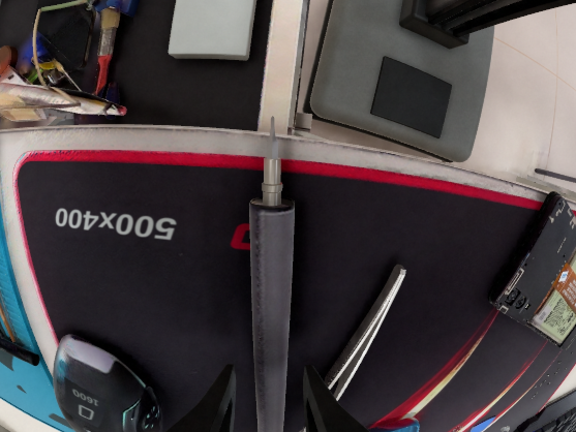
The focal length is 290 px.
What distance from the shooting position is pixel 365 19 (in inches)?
21.93

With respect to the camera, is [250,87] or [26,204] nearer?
[26,204]

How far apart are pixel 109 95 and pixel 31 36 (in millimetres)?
164

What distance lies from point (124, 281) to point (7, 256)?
3.50 inches

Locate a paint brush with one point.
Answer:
(113, 12)

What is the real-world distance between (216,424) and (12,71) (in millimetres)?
381

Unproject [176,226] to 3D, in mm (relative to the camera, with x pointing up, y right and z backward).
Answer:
(-4, -45, -112)

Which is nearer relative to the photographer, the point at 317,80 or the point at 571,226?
the point at 571,226

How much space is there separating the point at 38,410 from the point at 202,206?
0.989ft

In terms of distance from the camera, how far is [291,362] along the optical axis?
0.455 ft

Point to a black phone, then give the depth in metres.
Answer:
(552, 309), 0.133 metres

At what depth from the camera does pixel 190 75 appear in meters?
0.235

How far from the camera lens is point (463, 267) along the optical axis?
0.125 meters

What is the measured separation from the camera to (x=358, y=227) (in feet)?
0.380

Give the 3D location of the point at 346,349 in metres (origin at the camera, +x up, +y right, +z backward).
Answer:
(-0.066, 0.030, -0.132)

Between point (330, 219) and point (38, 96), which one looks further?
point (38, 96)

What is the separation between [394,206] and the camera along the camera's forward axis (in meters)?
0.114

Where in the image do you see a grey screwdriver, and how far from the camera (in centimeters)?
(275,265), 10.1 centimeters

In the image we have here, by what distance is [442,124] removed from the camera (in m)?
0.637

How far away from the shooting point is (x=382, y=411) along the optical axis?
0.161 m
